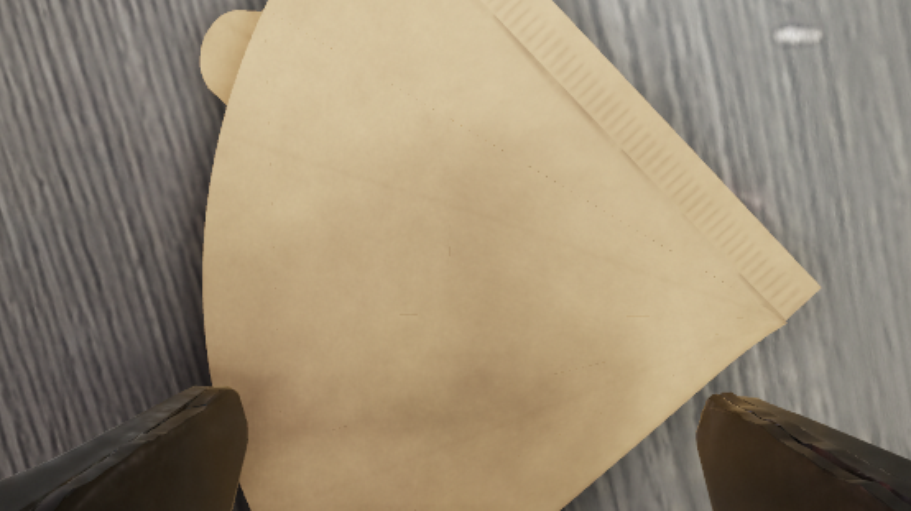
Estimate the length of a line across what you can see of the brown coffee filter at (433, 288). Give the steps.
Real size: about 11.4 cm
Edges: (202, 42), (605, 471)
Size in the image = sqrt((605 - 202)^2 + (471 - 42)^2) = 589 px
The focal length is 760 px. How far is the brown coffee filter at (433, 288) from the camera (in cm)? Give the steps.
Distance from the camera = focal length * real size / size in the image = 760 * 11.4 / 589 = 14.7 cm
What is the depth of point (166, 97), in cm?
14.6
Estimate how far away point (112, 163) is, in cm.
14.6
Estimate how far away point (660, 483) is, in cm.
15.7
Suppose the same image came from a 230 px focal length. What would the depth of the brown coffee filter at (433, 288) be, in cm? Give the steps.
Distance from the camera = focal length * real size / size in the image = 230 * 11.4 / 589 = 4.5 cm
